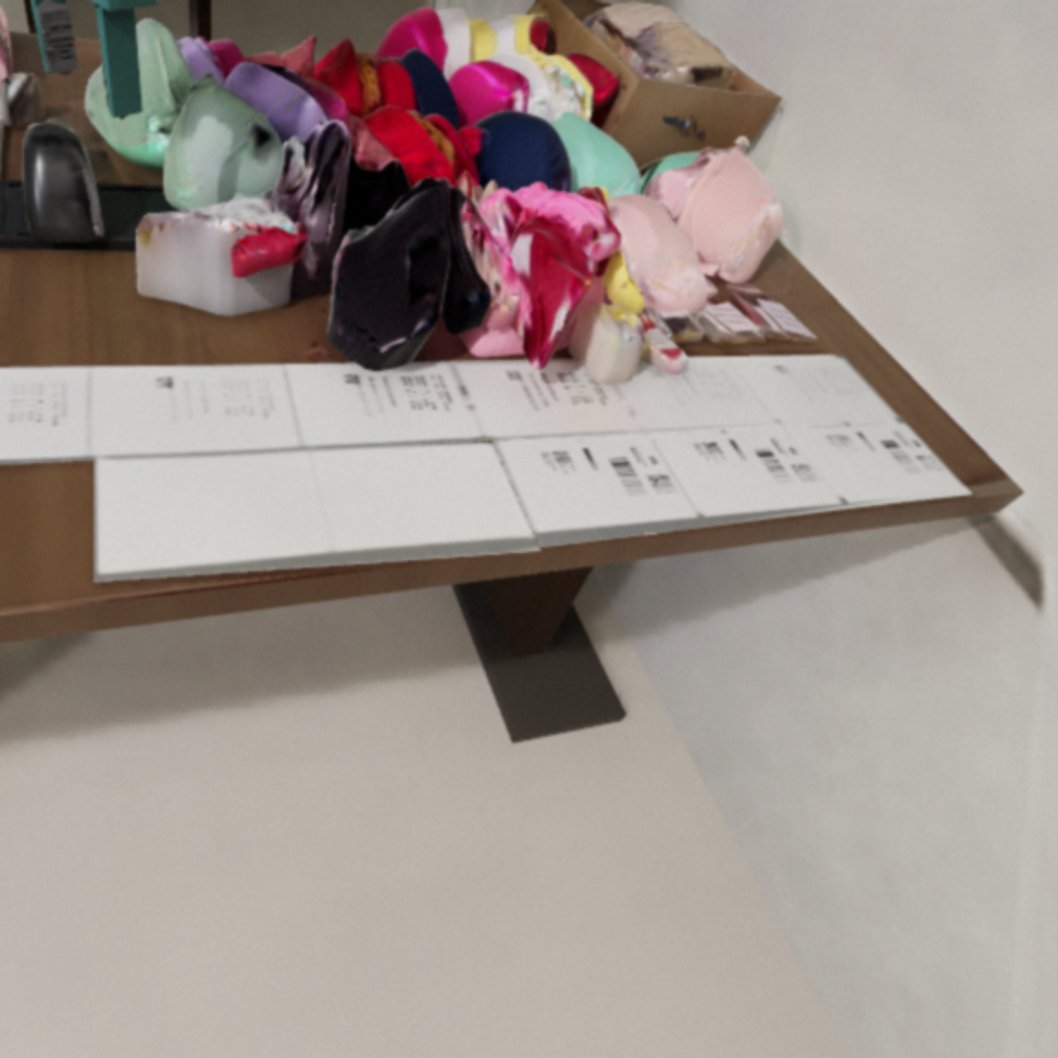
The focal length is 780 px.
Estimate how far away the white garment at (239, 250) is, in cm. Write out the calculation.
Real size ≈ 19.7 cm
Edges: (151, 297), (345, 194)
Apparent size = √((345 - 151)² + (297 - 194)²) = 220 px
Distance from the camera = focal length · real size / apparent size = 780 · 19.7 / 220 = 69.8 cm
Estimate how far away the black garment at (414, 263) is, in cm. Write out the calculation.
Real size ≈ 15.8 cm
Edges: (398, 367), (428, 176)
Apparent size = √((428 - 398)² + (367 - 176)²) = 193 px
Distance from the camera = focal length · real size / apparent size = 780 · 15.8 / 193 = 63.9 cm
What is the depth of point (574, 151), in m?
0.901
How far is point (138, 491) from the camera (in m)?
0.534
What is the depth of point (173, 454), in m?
0.563
